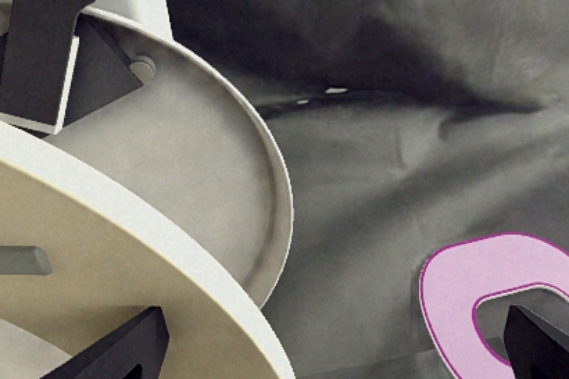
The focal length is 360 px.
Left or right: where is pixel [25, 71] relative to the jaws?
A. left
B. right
A. left
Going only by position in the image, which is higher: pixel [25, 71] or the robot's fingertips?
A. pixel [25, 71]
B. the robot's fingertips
A. pixel [25, 71]
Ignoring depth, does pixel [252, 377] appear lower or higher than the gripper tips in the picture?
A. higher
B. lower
B. lower
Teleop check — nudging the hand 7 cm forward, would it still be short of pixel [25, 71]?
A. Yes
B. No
A. Yes
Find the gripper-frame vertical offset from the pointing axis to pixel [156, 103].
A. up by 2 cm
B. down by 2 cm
A. up by 2 cm
